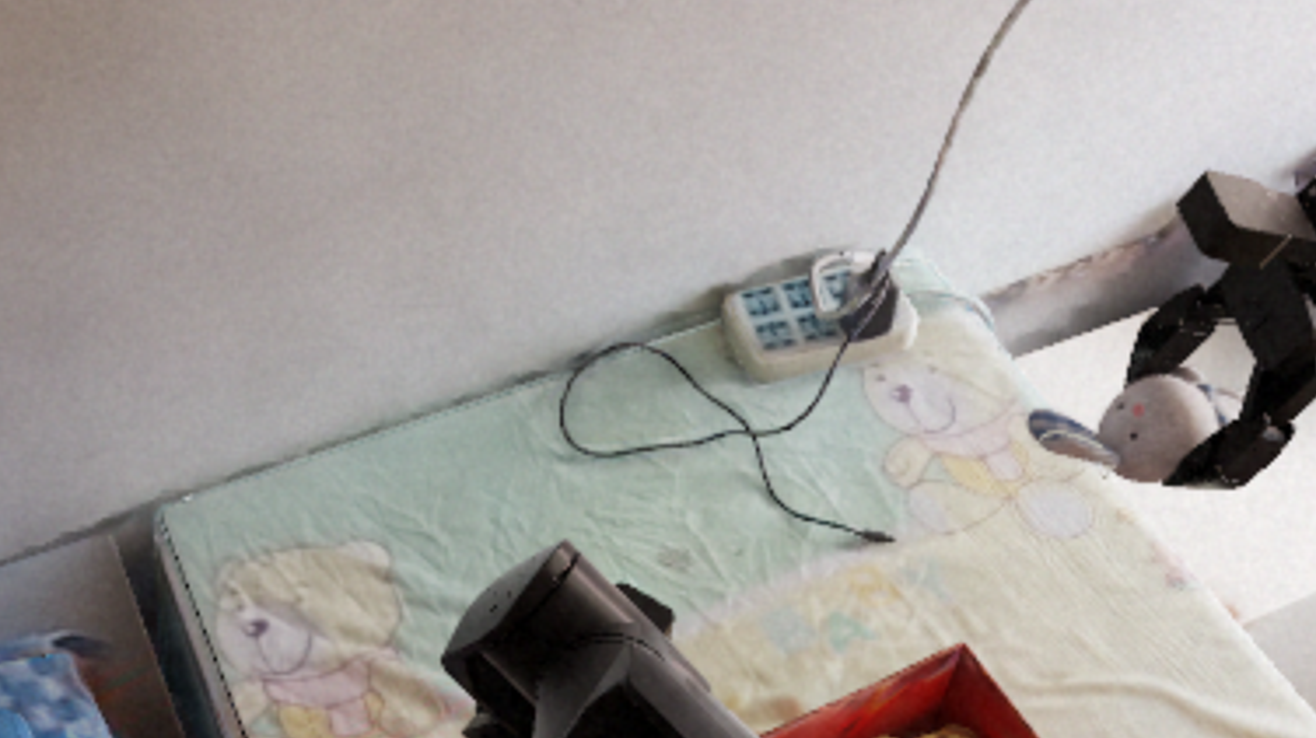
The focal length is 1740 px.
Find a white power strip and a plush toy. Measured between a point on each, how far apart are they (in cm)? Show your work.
White power strip: at (785, 330), depth ≈ 155.7 cm
Plush toy: at (1128, 431), depth ≈ 114.1 cm
Offset across the image ≈ 16.9 cm
Depth offset = 155.7 − 114.1 = 41.6 cm
Straight-line distance = √(offset across the image² + depth offset²) = √(16.9² + 41.6²) = 44.9 cm
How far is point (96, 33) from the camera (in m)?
1.131
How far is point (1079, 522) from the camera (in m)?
1.460
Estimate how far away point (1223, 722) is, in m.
1.330
